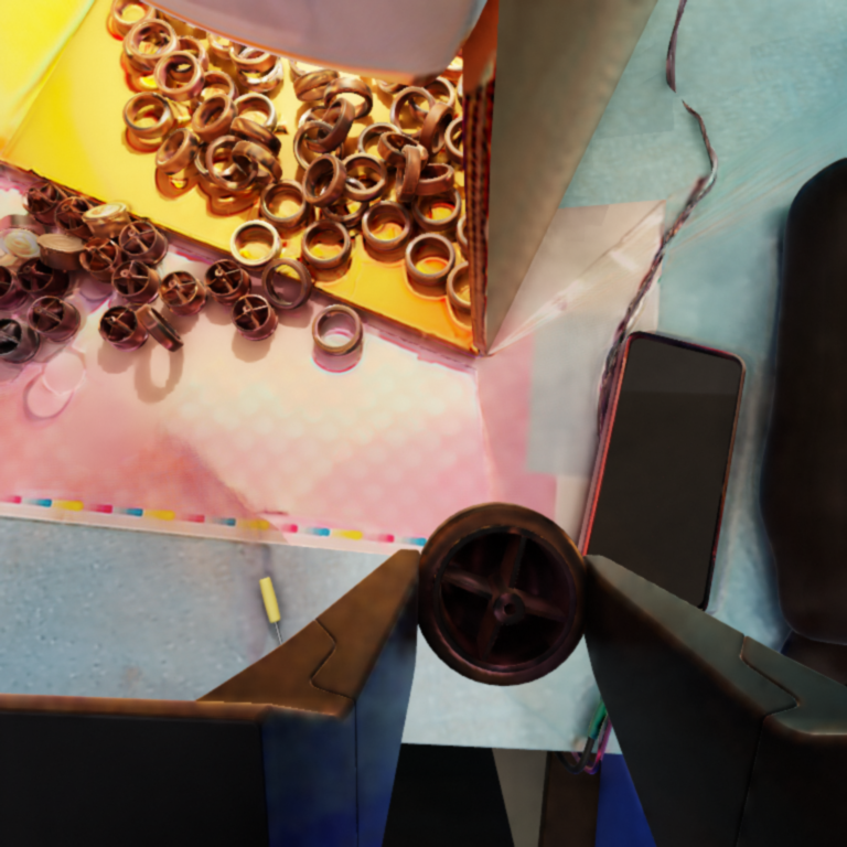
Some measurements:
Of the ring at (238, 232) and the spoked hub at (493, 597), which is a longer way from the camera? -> The ring
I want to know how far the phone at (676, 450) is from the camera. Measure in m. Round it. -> 0.32 m
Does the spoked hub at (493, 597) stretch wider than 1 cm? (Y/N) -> Y
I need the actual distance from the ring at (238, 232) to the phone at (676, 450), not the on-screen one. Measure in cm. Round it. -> 31 cm
